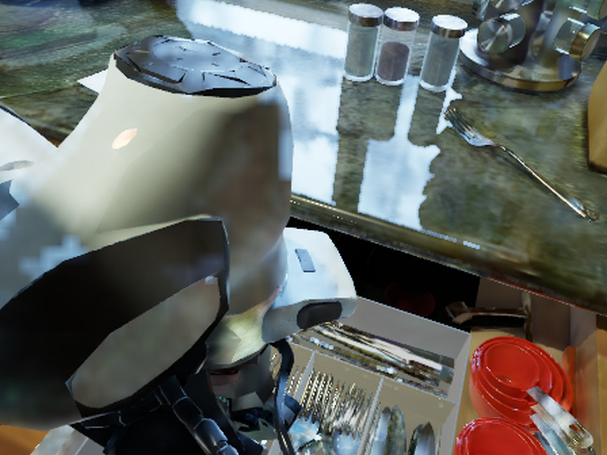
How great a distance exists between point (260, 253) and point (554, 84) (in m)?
0.603

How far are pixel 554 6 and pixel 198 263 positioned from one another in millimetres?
639

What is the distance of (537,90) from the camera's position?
70.2cm

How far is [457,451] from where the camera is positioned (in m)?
0.468

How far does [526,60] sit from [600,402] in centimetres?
45.4

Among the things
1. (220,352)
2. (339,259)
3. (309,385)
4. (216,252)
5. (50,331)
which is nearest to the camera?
(50,331)

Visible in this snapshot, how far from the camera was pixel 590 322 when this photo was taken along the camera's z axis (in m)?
0.557

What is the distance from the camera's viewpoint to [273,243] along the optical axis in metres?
0.269

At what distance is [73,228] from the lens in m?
0.187

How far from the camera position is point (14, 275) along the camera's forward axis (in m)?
0.178

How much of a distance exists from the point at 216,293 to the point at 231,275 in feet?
0.104

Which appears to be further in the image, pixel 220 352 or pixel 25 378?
pixel 220 352

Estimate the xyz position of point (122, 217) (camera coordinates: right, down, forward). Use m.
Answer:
(-0.066, -0.004, 0.196)

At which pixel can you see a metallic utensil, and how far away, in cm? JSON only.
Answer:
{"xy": [457, 320], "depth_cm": 58.4}

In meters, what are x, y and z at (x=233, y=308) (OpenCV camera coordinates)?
(-0.037, 0.043, 0.282)

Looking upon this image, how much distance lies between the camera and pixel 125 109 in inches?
7.95

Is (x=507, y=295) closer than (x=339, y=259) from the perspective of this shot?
No

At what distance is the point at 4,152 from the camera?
8.64 inches
